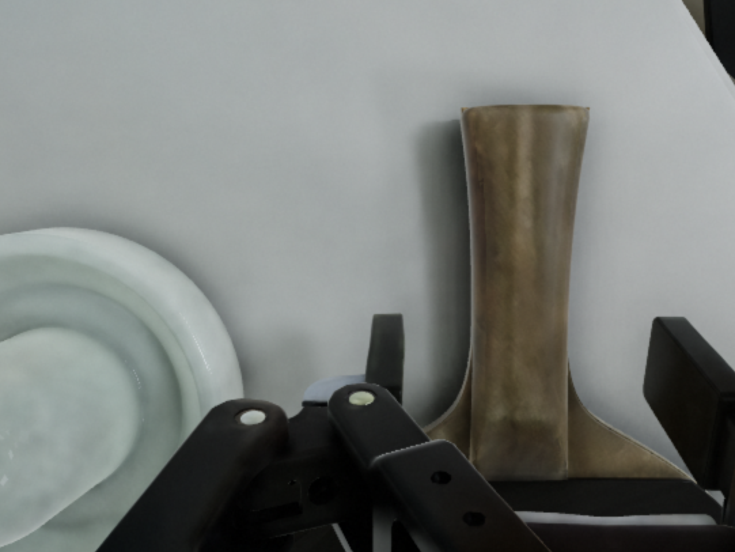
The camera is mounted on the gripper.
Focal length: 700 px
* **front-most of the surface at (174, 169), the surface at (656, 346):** The surface at (656, 346).
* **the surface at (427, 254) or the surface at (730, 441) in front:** The surface at (730, 441).
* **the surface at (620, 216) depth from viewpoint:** 19.7 cm.
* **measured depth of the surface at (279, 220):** 20.1 cm.
